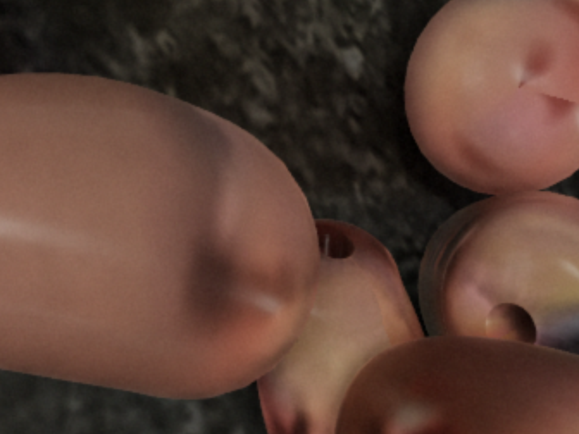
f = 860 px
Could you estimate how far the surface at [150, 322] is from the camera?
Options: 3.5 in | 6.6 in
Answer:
6.6 in
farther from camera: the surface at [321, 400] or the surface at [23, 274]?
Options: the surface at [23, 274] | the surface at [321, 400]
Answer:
the surface at [321, 400]
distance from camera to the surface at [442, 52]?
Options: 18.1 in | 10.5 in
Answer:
10.5 in
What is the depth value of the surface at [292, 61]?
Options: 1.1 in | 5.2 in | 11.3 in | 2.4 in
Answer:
11.3 in
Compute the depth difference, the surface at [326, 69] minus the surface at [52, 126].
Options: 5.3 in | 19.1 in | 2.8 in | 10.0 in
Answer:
5.3 in
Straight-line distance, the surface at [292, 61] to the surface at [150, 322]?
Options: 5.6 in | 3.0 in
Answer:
5.6 in
